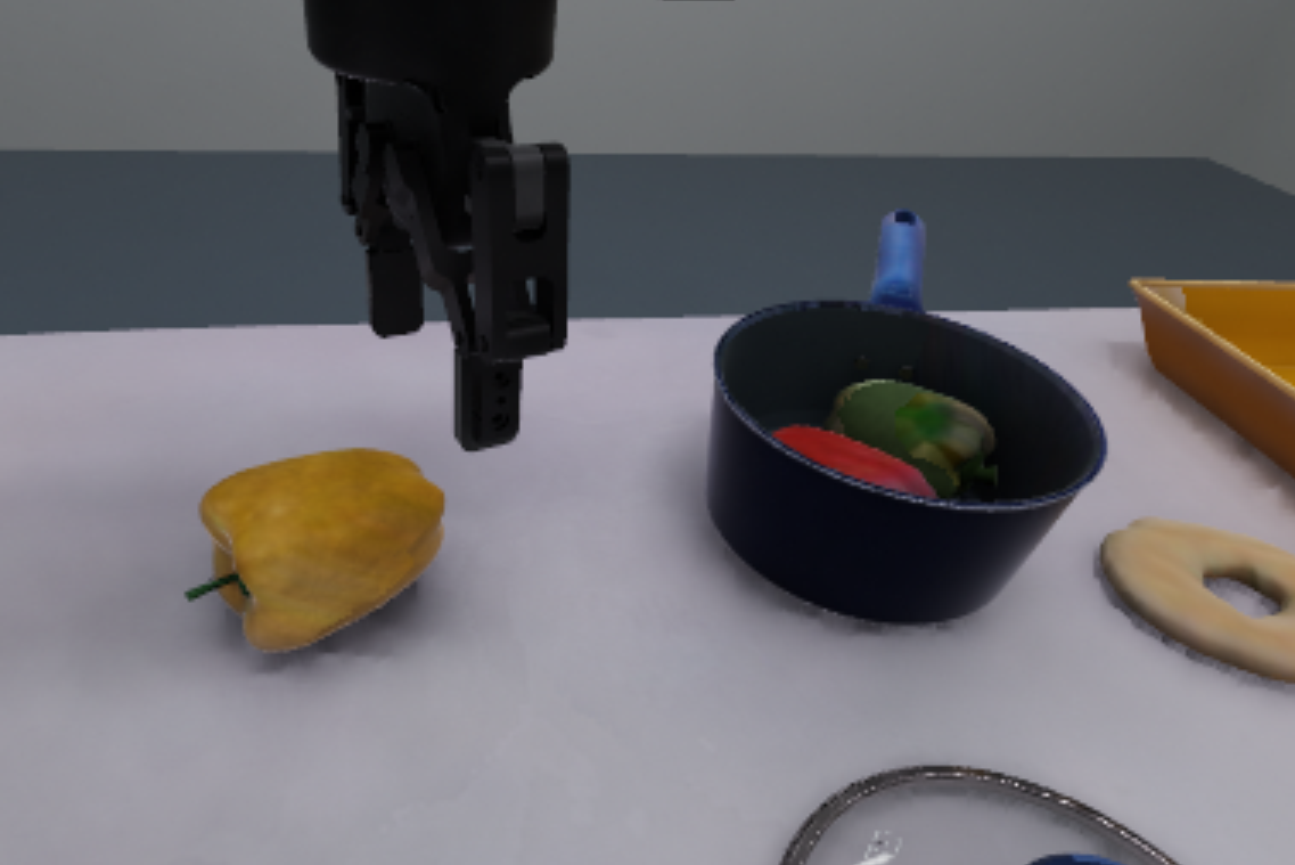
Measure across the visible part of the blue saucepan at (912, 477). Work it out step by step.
True size ≈ 17.7 cm
Opposite edges: (758, 311), (1007, 580)
Size in the image = √((1007 − 758)² + (580 − 311)²) = 367 px
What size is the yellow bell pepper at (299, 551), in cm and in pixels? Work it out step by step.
True size ≈ 10.0 cm
Opposite edges: (212, 569), (442, 523)
Size in the image = √((442 − 212)² + (569 − 523)²) = 235 px
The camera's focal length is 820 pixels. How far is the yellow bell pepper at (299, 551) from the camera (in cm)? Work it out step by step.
Depth = focal length × true size / size in the image = 820 × 10.0 / 235 = 34.9 cm
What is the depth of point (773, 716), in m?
0.337
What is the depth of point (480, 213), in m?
0.220
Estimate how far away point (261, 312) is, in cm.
211.6
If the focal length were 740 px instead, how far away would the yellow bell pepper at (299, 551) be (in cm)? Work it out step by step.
Depth = focal length × true size / size in the image = 740 × 10.0 / 235 = 31.5 cm
